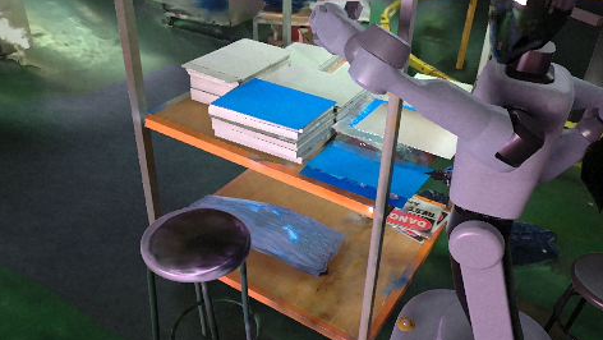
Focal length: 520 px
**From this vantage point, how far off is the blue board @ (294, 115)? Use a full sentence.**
The depth of the blue board @ (294, 115) is 1.72 metres.

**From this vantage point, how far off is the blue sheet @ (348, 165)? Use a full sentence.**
The depth of the blue sheet @ (348, 165) is 1.66 metres.

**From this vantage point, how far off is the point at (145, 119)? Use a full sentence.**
The depth of the point at (145, 119) is 1.95 metres.

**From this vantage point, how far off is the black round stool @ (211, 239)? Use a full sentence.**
The depth of the black round stool @ (211, 239) is 1.54 metres.

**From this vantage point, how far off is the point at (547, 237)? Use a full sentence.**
The depth of the point at (547, 237) is 2.57 metres.

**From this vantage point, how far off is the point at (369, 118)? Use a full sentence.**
The depth of the point at (369, 118) is 1.87 metres.

